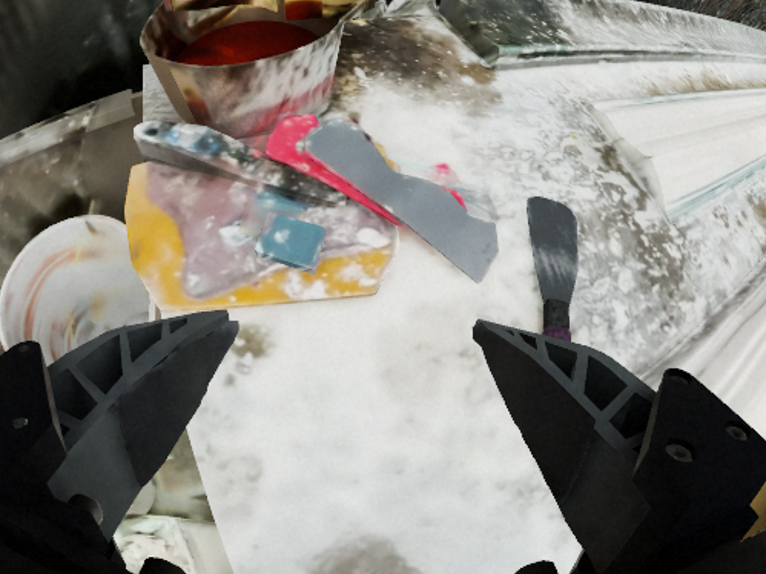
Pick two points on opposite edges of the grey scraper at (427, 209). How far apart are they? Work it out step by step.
Real span ≈ 15.7 cm
Edge pixels: (319, 129), (495, 260)
Span in the image = sqrt((495 - 319)^2 + (260 - 129)^2) = 219 px
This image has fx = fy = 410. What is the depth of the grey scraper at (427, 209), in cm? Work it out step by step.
Distance from the camera = focal length * real span / span in the image = 410 * 15.7 / 219 = 29.4 cm
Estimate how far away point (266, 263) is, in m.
0.251
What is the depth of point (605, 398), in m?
0.077
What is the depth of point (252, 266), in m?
0.249
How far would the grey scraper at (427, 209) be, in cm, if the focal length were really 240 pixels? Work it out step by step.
Distance from the camera = focal length * real span / span in the image = 240 * 15.7 / 219 = 17.2 cm
